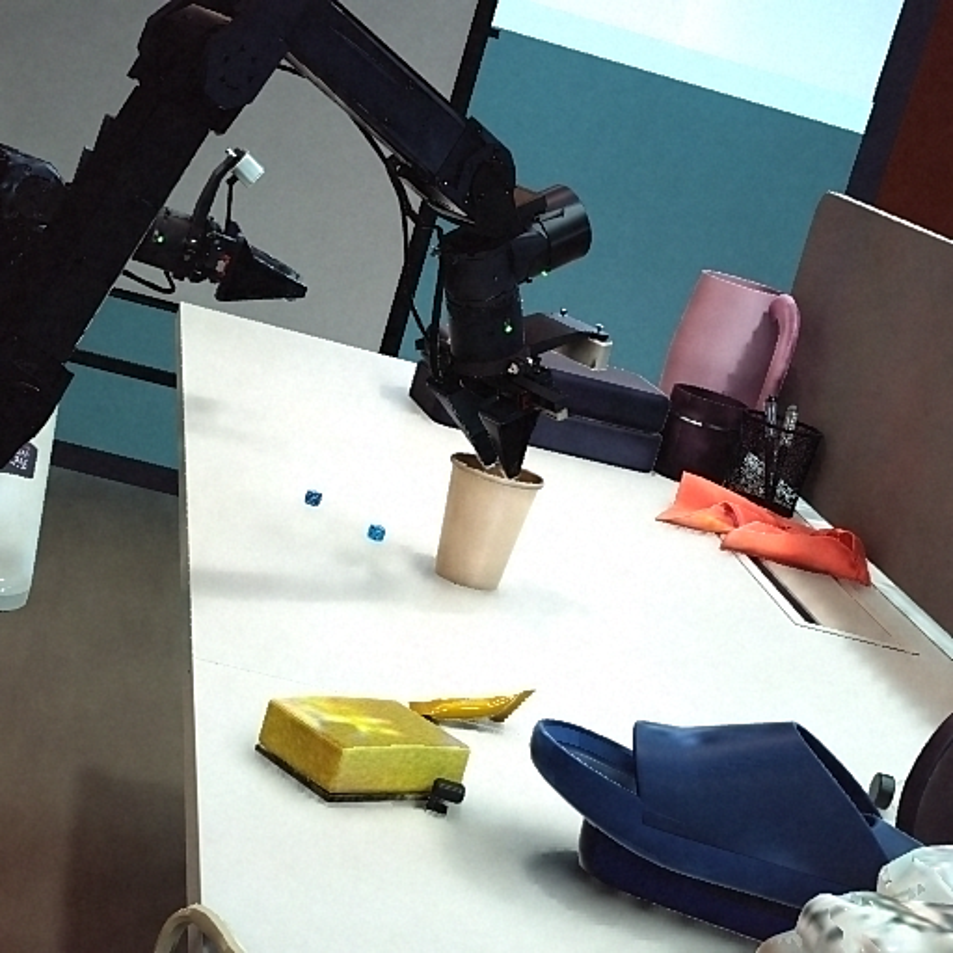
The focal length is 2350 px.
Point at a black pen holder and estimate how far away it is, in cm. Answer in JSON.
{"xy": [754, 499], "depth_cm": 254.3}
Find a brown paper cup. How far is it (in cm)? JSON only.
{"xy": [479, 510], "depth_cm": 183.6}
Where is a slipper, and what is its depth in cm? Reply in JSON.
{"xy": [771, 827], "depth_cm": 123.5}
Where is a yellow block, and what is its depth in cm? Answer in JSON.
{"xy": [391, 739], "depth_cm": 131.3}
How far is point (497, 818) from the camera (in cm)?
134.8
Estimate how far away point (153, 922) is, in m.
2.911
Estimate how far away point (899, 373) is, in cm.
238.2
